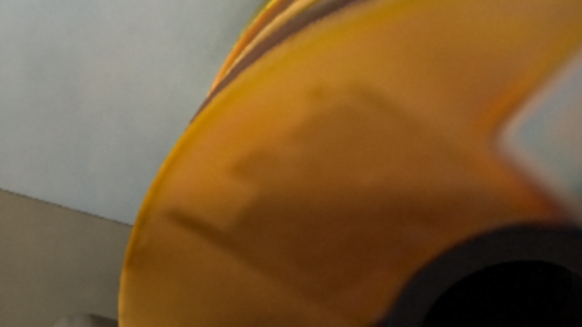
1. Which one is closer up, the spot at [424, 282] or the spot at [20, 206]? Answer in a sentence.
The spot at [424, 282] is in front.
2. What distance is the spot at [316, 119] from the camera at? In centimetres, please. Tell me briefly.
Around 9.2 cm.
3. I need to know: is the spot at [489, 196] over 14 cm from the camera? Write 1 for yes and 0 for no.
0
4. I'd like the distance from the camera to the spot at [105, 49]. In centimetres, please. Tell me briefly.
Approximately 15.3 cm.
5. Which of these is closer to the viewer: the spot at [47, 306] or the spot at [192, 191]? Answer in a sentence.
I'd say the spot at [192, 191].
